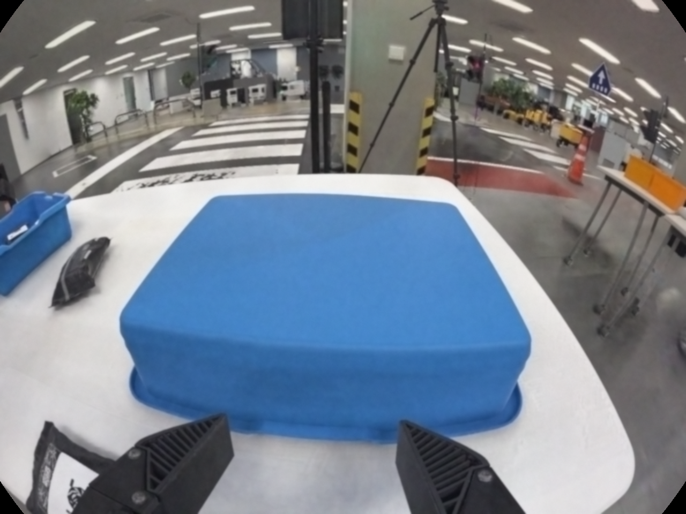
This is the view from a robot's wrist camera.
For the blue tray at (x=300, y=334) versus the orange parts bin at (x=656, y=189), closer to the camera is the blue tray.
The depth of the black packet at (x=86, y=265) is 24.4cm.
The front-to-back separation from the surface at (x=512, y=390) back to the surface at (x=570, y=354) is 5.4cm.
